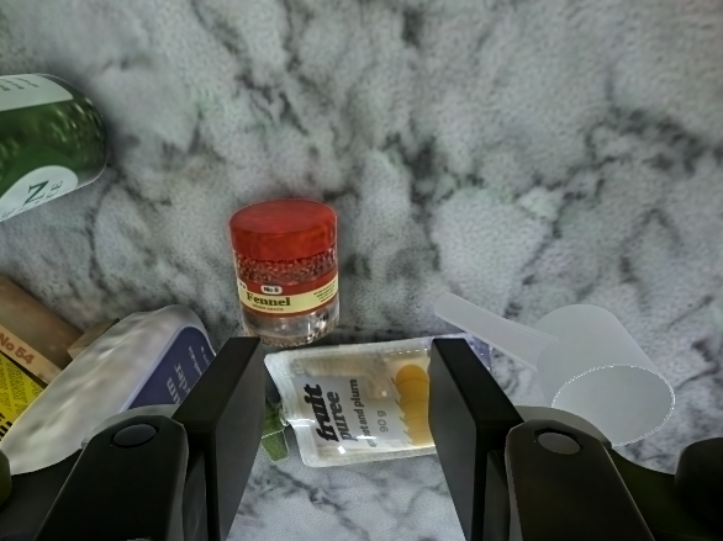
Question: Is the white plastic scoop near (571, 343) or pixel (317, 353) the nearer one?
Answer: The white plastic scoop near (571, 343).

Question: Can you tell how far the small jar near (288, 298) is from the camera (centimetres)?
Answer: Roughly 18.2 centimetres.

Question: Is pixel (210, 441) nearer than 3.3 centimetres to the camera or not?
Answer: no

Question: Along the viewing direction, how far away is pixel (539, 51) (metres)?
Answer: Around 0.174 metres.

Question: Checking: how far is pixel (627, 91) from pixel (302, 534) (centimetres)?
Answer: Estimated: 31.8 centimetres.

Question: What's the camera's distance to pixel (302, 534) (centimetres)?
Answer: Pixel (302, 534) sits about 31.7 centimetres away.

